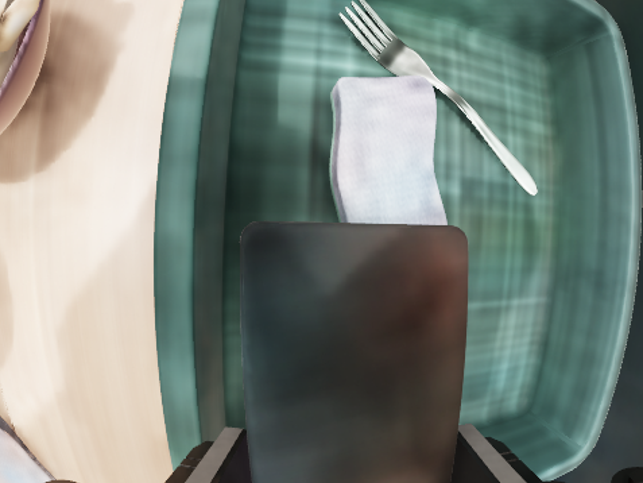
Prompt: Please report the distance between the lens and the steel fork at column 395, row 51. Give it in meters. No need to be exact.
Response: I'd say 0.20 meters.

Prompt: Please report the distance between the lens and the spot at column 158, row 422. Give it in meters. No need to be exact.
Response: I'd say 0.20 meters.

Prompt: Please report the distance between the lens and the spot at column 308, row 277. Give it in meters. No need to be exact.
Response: I'd say 0.07 meters.

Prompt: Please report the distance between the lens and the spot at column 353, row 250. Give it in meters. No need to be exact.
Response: I'd say 0.07 meters.

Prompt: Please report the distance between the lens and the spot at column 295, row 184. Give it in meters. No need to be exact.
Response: I'd say 0.19 meters.

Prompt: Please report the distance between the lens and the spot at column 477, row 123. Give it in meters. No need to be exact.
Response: I'd say 0.20 meters.

